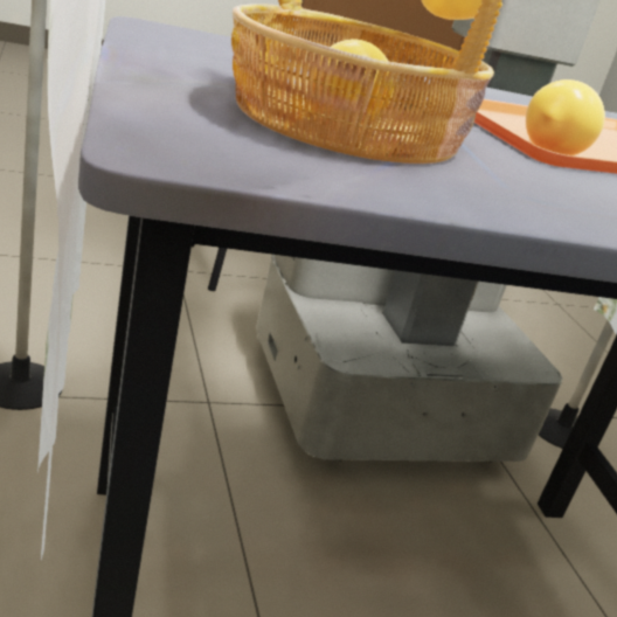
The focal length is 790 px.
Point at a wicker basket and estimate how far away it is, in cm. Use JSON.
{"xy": [441, 120], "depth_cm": 68.6}
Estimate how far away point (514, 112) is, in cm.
100.0
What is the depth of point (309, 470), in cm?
149.6
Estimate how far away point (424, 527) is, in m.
1.43
